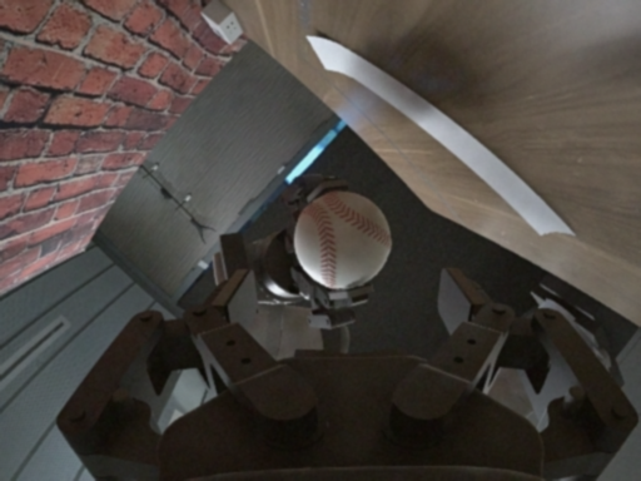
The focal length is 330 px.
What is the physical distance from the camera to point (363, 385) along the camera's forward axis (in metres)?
0.072

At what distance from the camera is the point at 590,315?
34.4 centimetres

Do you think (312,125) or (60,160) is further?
(312,125)

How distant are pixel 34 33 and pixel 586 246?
26.18 inches

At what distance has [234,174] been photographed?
1932mm

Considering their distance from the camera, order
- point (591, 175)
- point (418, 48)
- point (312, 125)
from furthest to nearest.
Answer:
1. point (312, 125)
2. point (418, 48)
3. point (591, 175)

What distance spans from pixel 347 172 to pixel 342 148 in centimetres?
14.4

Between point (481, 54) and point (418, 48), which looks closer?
point (481, 54)

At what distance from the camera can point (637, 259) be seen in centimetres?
16.8

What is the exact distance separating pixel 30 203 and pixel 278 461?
72.9 cm

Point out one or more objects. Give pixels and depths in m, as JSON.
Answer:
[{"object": "white baseball", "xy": [337, 238], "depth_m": 0.217}, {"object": "white paper strip", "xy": [497, 174], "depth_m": 0.302}, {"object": "white power outlet box", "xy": [229, 30], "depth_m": 0.617}]

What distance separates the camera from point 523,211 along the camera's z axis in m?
0.312

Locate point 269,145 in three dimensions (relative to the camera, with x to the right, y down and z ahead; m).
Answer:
(-0.302, -0.564, 1.899)

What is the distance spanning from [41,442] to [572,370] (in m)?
1.555

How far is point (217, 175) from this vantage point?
1927mm

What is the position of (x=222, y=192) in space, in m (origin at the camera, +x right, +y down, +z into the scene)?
(-0.605, -0.296, 1.956)

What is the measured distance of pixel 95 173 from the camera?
0.679m

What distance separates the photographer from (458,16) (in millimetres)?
155
